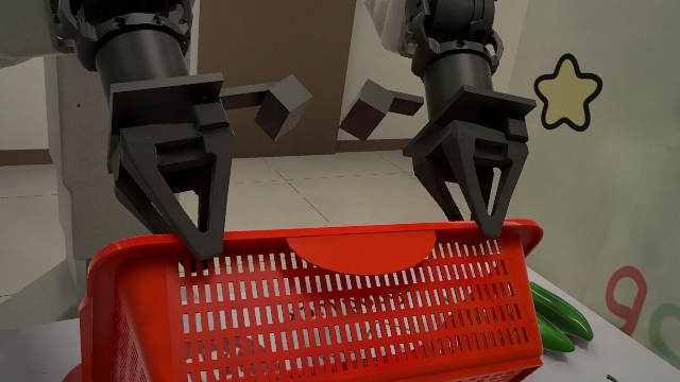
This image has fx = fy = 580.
the spot at x=129, y=183 camera range (centimetres) ... 37.1
viewer distance to the spot at x=514, y=278 (centimetres) ... 44.3
depth at the red plastic basket @ x=138, y=281 (centimetres) ... 34.4
